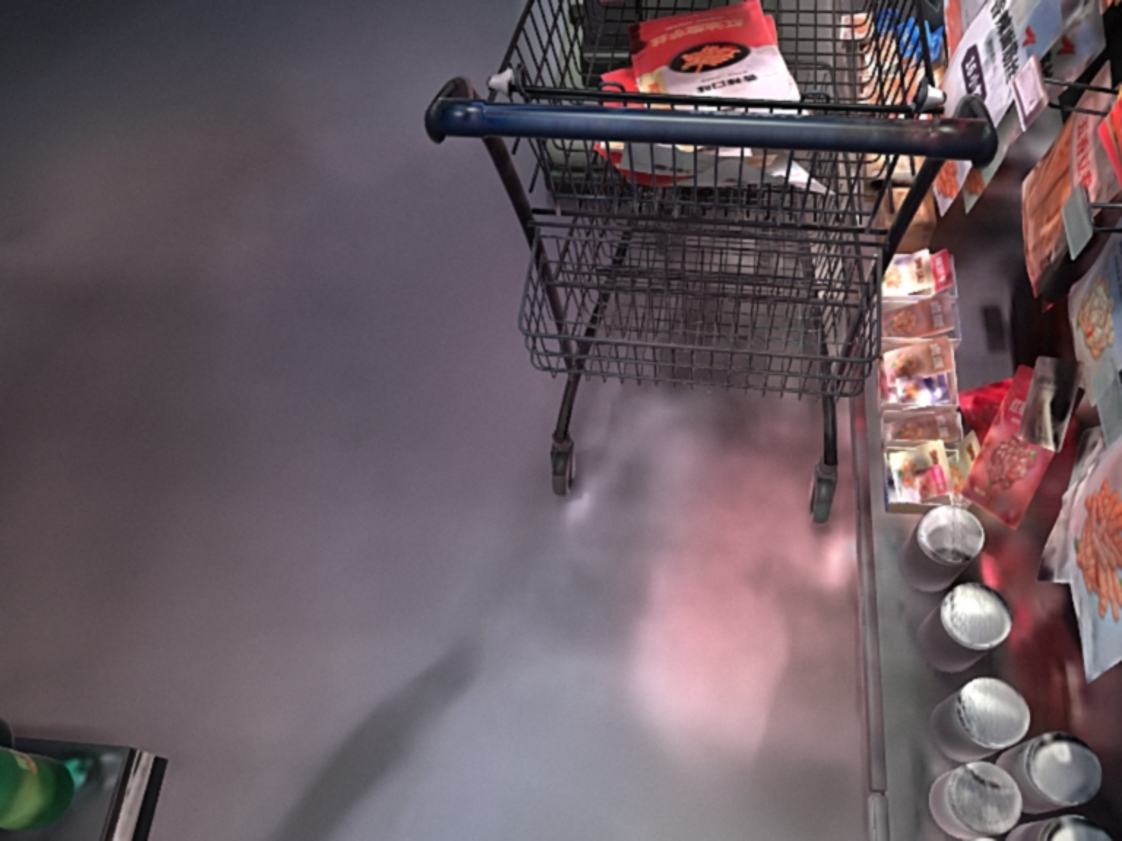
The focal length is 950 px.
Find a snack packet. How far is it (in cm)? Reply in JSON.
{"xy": [1055, 392], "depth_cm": 118.7}
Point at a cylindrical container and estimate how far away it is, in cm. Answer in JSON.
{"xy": [1046, 776], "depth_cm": 118.8}
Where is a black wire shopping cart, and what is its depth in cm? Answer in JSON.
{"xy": [969, 130], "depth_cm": 74.8}
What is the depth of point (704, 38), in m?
1.18
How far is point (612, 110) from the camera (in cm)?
79.9
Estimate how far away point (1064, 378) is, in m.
1.18
